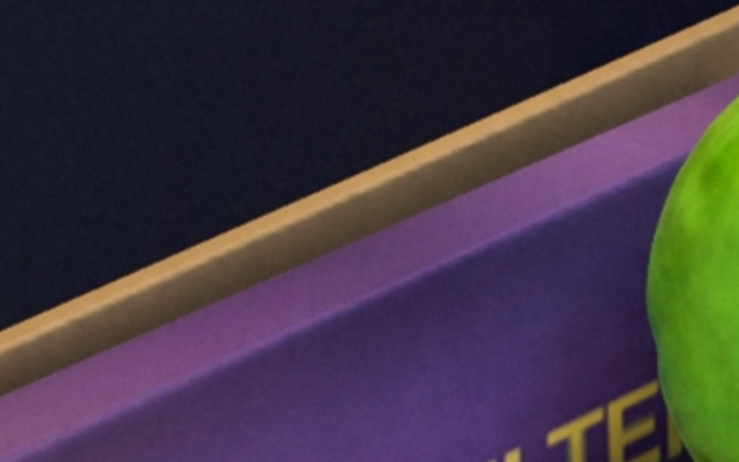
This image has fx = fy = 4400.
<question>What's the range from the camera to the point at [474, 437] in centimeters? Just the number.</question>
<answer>63.3</answer>
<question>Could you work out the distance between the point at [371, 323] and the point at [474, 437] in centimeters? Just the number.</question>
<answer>3.1</answer>
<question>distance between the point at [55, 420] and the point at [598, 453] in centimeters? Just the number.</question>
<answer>10.7</answer>
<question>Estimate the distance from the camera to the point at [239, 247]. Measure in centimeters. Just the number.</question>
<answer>61.6</answer>
